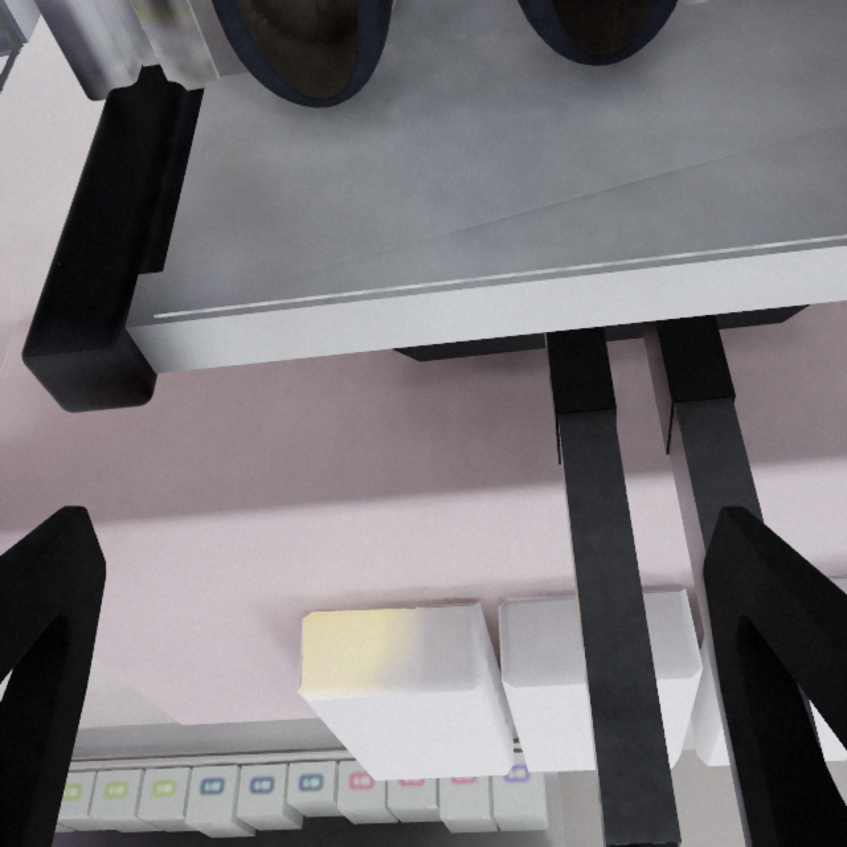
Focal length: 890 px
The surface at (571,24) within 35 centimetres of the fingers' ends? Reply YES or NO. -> YES.
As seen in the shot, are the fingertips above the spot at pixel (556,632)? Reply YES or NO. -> YES.
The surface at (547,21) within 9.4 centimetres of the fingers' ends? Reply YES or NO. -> NO.
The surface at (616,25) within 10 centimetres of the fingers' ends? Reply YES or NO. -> NO.
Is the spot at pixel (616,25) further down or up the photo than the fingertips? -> Up.
